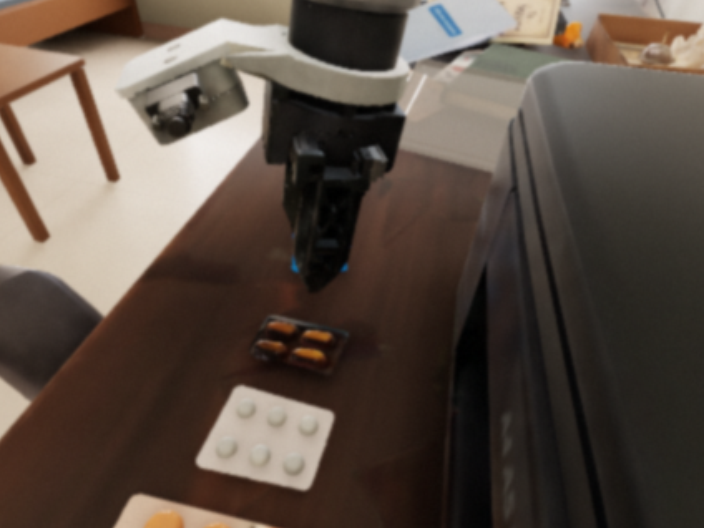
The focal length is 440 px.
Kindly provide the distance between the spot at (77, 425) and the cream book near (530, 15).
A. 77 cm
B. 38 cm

A

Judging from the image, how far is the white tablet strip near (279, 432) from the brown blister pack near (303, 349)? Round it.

5 cm

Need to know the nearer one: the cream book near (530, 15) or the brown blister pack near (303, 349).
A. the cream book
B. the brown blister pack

B

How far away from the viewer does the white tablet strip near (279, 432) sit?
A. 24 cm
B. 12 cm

A

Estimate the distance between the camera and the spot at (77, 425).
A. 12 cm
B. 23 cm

B

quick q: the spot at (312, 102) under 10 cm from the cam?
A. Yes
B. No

B

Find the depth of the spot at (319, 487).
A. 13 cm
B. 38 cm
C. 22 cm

C

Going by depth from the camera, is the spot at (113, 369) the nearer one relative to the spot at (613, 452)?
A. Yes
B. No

B

